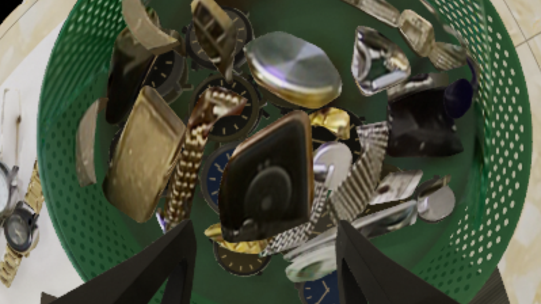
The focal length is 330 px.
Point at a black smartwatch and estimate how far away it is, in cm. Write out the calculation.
Pixel: (270, 201)
Edges: (263, 129), (268, 237)
Apparent size = √((268 − 263)² + (237 − 129)²) = 108 px
Real size ≈ 4.8 cm
Distance from the camera = focal length × real size ÷ apparent size = 330 × 4.8 ÷ 108 = 14.7 cm
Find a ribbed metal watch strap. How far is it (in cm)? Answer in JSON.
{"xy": [355, 181], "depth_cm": 16.3}
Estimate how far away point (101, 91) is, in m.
0.166
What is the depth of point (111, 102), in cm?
13.4
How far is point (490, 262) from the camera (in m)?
0.132
